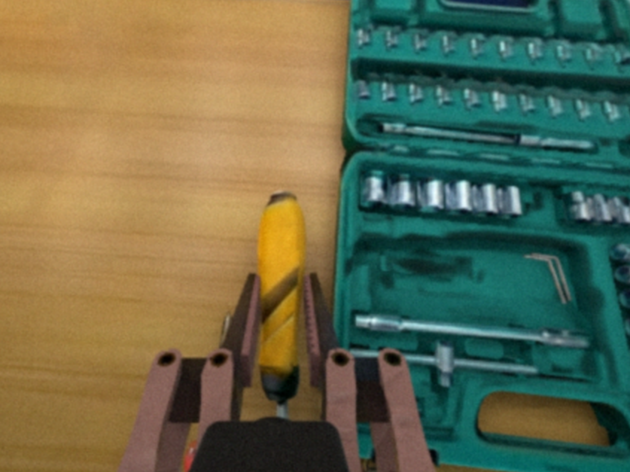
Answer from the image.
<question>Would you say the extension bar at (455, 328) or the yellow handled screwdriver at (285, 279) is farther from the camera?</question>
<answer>The extension bar.</answer>
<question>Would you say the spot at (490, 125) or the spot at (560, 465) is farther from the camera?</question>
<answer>The spot at (490, 125).</answer>
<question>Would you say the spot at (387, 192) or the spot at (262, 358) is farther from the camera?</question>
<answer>The spot at (387, 192).</answer>
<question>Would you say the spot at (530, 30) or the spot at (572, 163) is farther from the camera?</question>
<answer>The spot at (530, 30).</answer>
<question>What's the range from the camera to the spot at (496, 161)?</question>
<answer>About 224mm.</answer>
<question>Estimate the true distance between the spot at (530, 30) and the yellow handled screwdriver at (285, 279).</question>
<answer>About 315mm.</answer>
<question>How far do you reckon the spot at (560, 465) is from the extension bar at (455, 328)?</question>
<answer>About 86mm.</answer>
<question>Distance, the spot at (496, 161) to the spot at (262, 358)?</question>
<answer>About 213mm.</answer>
